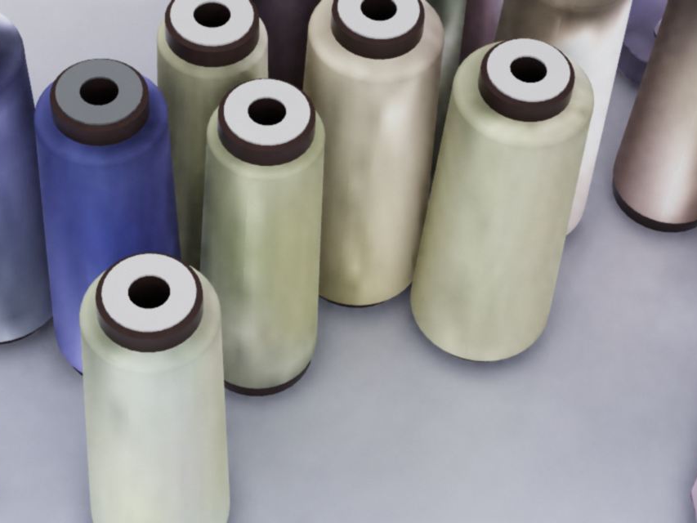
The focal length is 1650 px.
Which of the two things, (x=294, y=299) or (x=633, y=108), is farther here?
(x=633, y=108)

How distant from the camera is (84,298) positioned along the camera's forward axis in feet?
1.389

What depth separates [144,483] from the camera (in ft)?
1.492

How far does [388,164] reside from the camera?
500 mm

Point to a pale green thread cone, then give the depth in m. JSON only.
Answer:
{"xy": [137, 363], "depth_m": 0.412}

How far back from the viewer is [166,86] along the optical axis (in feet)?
1.572

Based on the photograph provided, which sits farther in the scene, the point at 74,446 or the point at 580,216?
the point at 580,216

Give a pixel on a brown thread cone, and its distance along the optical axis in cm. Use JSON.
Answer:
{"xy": [681, 125], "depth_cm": 54.6}

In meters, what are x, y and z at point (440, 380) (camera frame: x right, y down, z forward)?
(0.031, 0.039, 0.548)

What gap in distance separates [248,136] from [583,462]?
0.166 meters

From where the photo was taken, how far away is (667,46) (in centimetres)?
52.9

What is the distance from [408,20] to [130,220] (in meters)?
0.097

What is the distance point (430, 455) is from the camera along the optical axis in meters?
0.531

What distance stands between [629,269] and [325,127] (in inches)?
5.63

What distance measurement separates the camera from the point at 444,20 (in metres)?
0.519

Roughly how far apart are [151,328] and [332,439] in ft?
0.450

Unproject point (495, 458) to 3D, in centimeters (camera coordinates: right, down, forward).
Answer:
(4.7, 6.3, 53.1)

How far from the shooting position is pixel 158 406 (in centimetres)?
42.5
